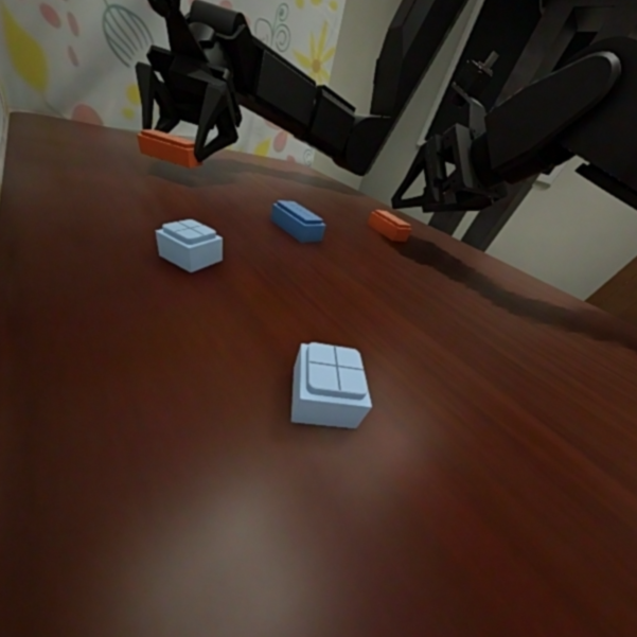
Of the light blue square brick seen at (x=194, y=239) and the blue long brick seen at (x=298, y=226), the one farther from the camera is the blue long brick.
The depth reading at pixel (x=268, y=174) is 50.8 centimeters.
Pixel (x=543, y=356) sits 21.4 centimeters from the camera.
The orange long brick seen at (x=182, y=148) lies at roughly 29.1 centimeters from the camera.
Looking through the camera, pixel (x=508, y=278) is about 37.3 centimeters away.
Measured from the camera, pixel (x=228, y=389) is 11.2 centimeters away.
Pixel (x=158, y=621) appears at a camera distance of 5.9 centimeters.
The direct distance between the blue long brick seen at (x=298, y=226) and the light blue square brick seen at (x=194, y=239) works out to 12.8 centimeters.
